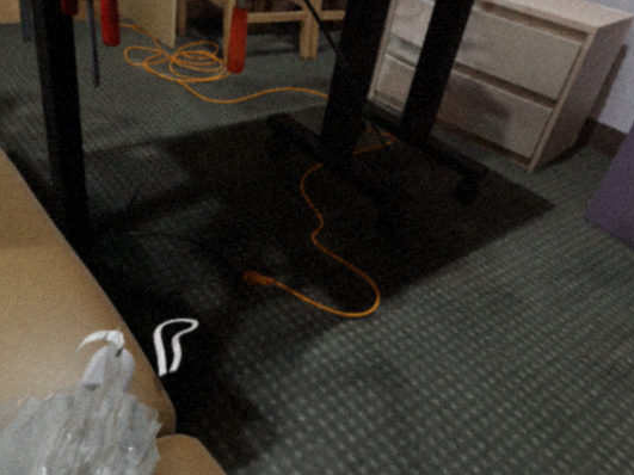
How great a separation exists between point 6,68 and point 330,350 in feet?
5.566

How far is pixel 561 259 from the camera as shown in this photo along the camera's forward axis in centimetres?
161.8

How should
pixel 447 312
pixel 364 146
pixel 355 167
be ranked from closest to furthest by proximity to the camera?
pixel 447 312 → pixel 355 167 → pixel 364 146

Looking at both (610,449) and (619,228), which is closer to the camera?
(610,449)

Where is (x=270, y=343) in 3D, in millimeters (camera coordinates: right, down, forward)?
(-97, 220, 1153)

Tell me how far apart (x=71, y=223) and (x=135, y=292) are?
22.6cm

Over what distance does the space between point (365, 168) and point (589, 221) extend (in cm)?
80.4

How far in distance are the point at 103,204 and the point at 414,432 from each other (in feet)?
3.143

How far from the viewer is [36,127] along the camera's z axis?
5.606 feet

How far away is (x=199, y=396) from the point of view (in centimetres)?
101.3

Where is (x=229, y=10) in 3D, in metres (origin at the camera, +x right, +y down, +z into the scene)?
(-0.363, -0.946, 2.294)

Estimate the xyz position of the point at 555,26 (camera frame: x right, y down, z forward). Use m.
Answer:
(0.784, -0.693, 1.856)

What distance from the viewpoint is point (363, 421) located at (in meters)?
1.036

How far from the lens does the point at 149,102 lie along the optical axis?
1999mm

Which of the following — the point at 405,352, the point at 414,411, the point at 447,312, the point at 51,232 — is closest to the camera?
the point at 51,232

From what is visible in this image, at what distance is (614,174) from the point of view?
1736 mm

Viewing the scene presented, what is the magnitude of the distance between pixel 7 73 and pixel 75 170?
1.117 meters

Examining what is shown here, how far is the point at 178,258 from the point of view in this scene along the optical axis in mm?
1319

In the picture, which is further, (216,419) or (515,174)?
(515,174)

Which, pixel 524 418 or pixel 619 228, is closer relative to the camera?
pixel 524 418

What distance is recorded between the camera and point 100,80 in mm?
2079

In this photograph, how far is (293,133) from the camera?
1664mm

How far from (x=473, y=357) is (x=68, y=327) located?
94.3 centimetres
